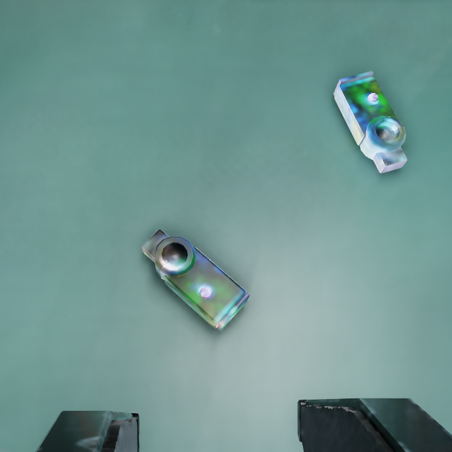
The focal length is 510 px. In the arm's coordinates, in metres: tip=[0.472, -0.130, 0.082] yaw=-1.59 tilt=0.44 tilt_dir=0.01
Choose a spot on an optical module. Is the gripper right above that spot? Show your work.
Optical module: pixel (364, 95)
Spot straight below the gripper: (205, 423)
Gap right in the image ~ 0.053 m
Gap up in the image ~ 0.099 m
Image right, in the arm's axes = (cos(yaw), sin(yaw)) = (cos(-1.59), sin(-1.59)) = (-0.019, -1.000)
Image up, in the arm's axes = (-sin(yaw), cos(yaw)) = (1.000, -0.019)
Move = gap right * image right + gap up * image up = 0.053 * (-0.019, -1.000) + 0.099 * (1.000, -0.019) = (0.098, -0.055) m
New position = tip + move = (0.472, -0.130) + (0.098, -0.055) = (0.570, -0.185) m
Length of the move = sqrt(0.098**2 + (-0.055)**2) = 0.112 m
Lined up (within 0.02 m)? 0.112 >= 0.02, so no
